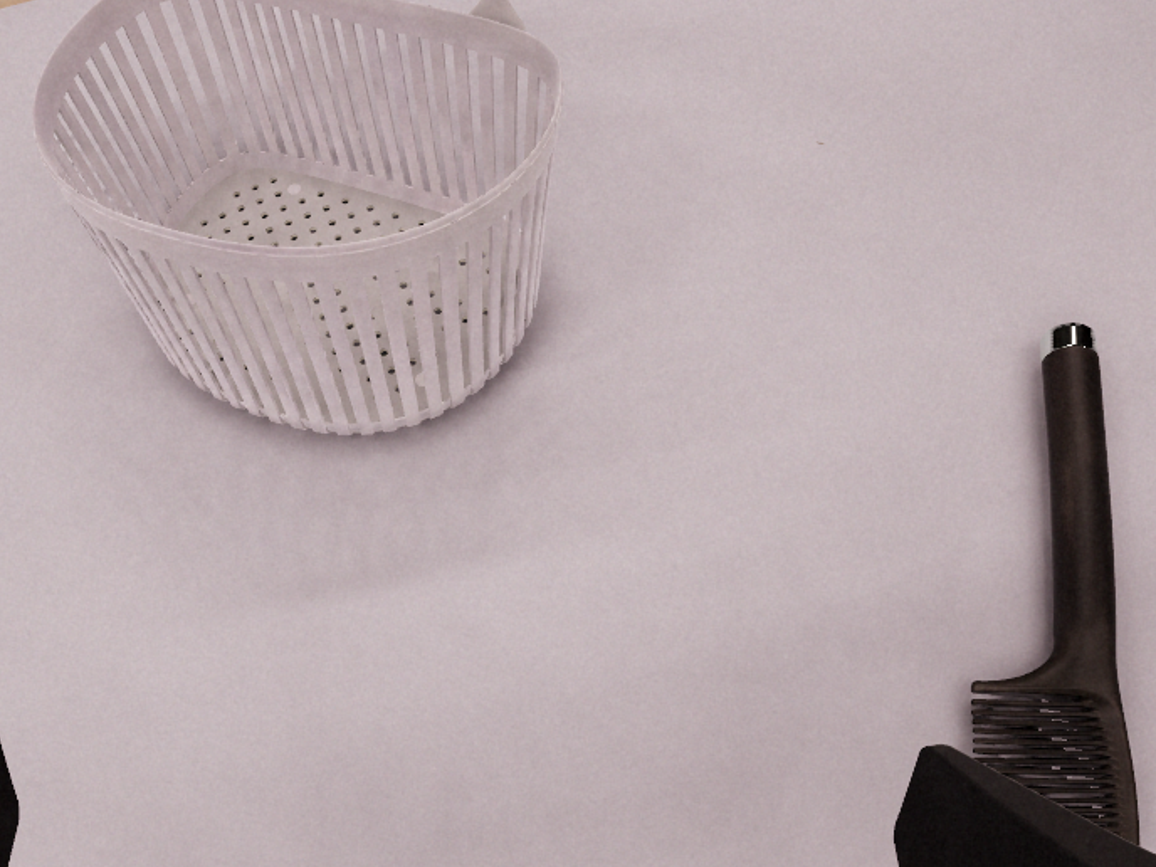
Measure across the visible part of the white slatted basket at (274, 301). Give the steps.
Actual span ≈ 12.1 cm
Edge pixels: (114, 272), (518, 15)
Span in pixels = √((518 − 114)² + (272 − 15)²) = 479 px
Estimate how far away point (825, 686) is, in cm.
26.6
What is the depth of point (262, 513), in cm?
29.8
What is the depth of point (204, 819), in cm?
25.6
